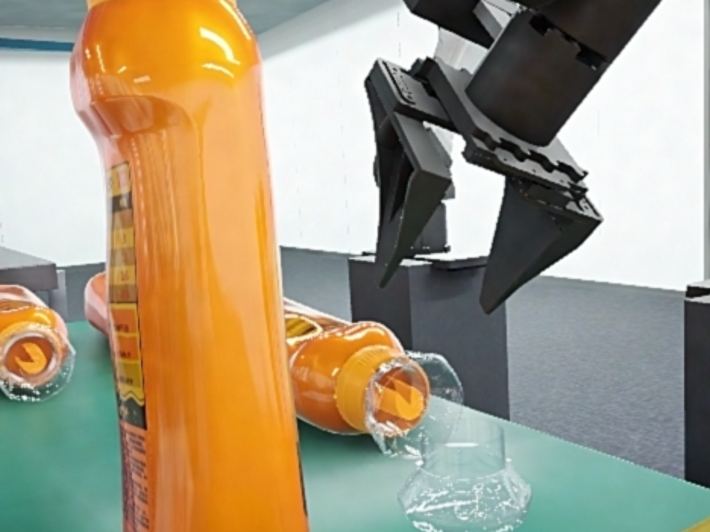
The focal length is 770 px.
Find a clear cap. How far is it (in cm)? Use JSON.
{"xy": [396, 414], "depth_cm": 44.2}
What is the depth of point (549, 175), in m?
0.406
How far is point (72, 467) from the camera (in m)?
0.486
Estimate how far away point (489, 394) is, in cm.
95.0
